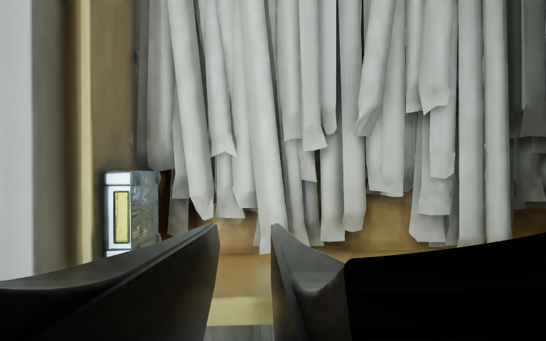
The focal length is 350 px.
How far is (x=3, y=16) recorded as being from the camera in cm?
12.6

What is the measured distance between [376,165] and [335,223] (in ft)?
0.140

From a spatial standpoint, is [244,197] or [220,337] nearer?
[244,197]

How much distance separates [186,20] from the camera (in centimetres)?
18.9

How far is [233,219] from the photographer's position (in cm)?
23.1

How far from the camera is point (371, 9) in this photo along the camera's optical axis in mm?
200

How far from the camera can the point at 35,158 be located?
0.127m

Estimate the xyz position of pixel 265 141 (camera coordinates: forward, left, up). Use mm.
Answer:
(196, 4, 16)

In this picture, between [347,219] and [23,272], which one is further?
[347,219]

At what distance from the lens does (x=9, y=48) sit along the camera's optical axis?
0.413ft

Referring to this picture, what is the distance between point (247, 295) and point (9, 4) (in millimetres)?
142

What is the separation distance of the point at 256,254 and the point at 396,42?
0.155 m

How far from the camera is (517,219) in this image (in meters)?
0.238

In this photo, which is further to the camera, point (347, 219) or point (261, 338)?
point (261, 338)

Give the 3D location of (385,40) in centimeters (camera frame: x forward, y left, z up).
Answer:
(19.7, -6.3, 7.3)

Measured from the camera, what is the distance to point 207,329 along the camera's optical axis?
0.934 m

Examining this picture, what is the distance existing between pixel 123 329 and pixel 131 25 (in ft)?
0.620

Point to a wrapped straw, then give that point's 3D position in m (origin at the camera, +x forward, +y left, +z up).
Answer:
(371, 69), at (0.196, -0.055, 0.056)
